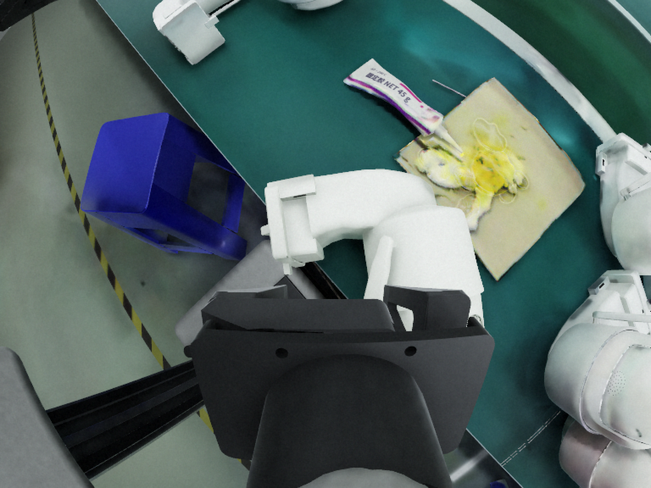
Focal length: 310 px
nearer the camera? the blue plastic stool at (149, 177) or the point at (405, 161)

Pretty sure it's the point at (405, 161).

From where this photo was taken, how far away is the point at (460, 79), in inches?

Maybe 13.1 inches.

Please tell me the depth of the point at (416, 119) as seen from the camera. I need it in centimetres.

30.3 centimetres.

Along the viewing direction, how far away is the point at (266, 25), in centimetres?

That's 37.8 centimetres.

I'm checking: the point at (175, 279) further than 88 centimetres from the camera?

Yes

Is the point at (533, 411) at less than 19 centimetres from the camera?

No

